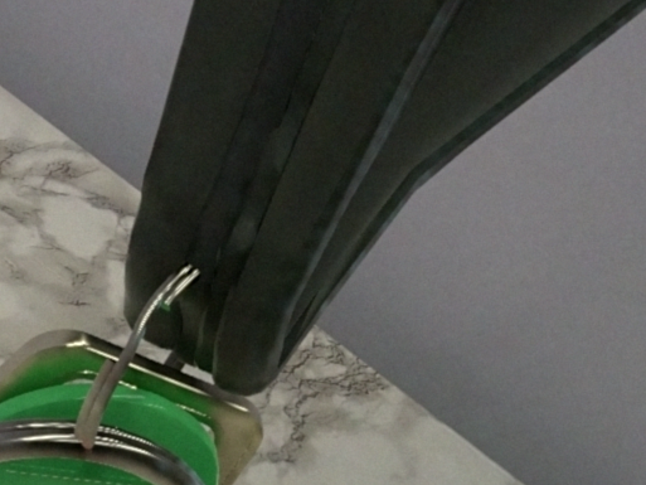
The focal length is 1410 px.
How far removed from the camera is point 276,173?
0.336 feet

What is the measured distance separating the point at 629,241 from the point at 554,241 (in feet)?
0.123

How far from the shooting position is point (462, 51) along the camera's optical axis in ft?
0.436

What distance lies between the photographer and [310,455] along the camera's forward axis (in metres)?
0.627

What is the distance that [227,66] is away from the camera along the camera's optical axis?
0.337ft

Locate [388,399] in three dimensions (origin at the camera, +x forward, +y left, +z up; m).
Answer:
(0.709, -0.033, -0.079)

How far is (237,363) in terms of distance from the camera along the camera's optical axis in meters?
0.106

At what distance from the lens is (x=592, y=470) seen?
0.757 meters

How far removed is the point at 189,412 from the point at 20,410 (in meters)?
0.014

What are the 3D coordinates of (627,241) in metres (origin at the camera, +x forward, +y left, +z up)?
(0.722, -0.155, 0.000)

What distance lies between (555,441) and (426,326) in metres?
0.093

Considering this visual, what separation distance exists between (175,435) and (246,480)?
48.1 cm

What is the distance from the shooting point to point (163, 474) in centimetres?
10.7

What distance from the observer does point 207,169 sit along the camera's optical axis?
103 millimetres

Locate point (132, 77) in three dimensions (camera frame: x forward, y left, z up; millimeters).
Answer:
(793, 107, 93)

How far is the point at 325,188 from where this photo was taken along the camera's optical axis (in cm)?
10.2
